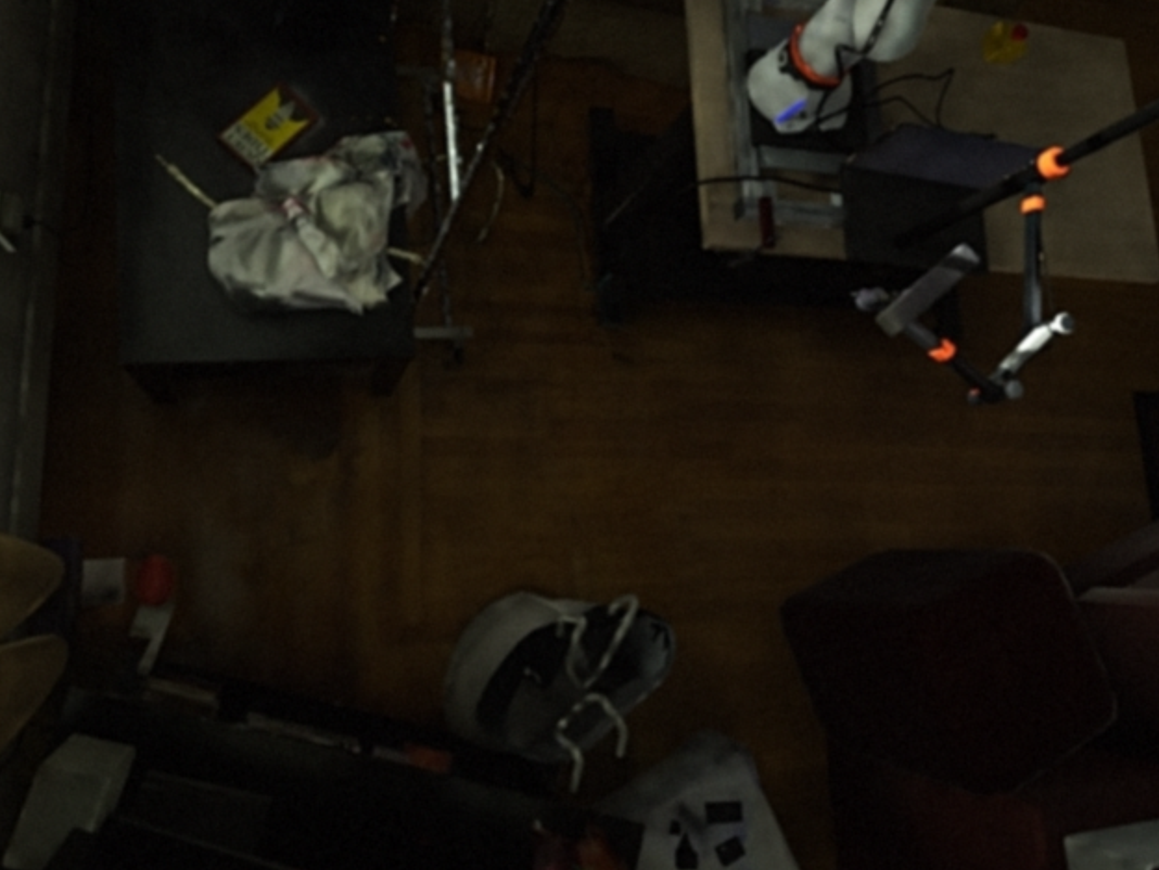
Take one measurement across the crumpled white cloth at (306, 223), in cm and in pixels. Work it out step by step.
Physical size ≈ 33.9 cm
Edges: (210, 223), (387, 223)
Size in the image = 387 − 210 = 177 px
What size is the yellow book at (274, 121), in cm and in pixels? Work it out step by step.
Physical size ≈ 18.6 cm
Edges: (234, 157), (300, 98)
Size in the image = √((300 − 234)² + (157 − 98)²) = 89 px
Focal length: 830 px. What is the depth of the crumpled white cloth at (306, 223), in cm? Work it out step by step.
Distance = focal length × physical size ÷ size in the image = 830 × 33.9 ÷ 177 = 159.0 cm
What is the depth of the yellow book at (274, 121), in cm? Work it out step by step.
Distance = focal length × physical size ÷ size in the image = 830 × 18.6 ÷ 89 = 173.5 cm
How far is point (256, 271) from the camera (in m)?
1.595
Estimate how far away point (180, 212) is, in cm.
162.7
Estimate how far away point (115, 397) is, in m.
1.958
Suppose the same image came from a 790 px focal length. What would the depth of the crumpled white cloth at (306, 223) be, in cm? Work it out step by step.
Distance = focal length × physical size ÷ size in the image = 790 × 33.9 ÷ 177 = 151.3 cm
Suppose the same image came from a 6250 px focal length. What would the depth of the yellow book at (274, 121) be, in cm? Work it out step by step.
Distance = focal length × physical size ÷ size in the image = 6250 × 18.6 ÷ 89 = 1306.2 cm
